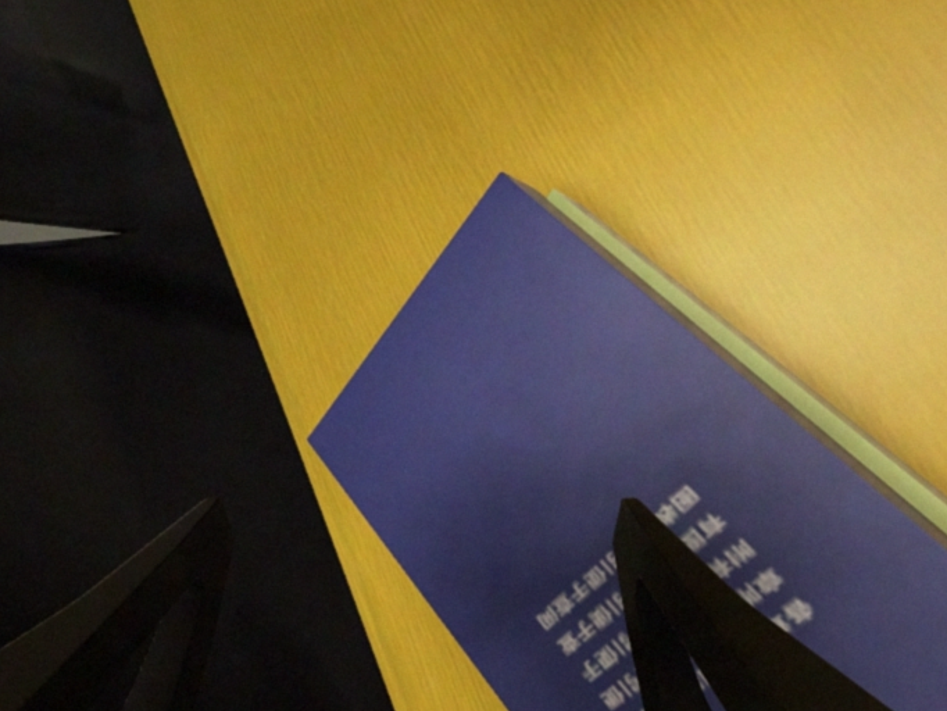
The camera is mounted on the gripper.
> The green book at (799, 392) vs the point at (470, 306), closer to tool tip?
the point at (470, 306)
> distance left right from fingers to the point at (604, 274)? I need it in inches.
right 2.4 inches
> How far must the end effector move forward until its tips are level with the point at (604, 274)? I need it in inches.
4.0 inches
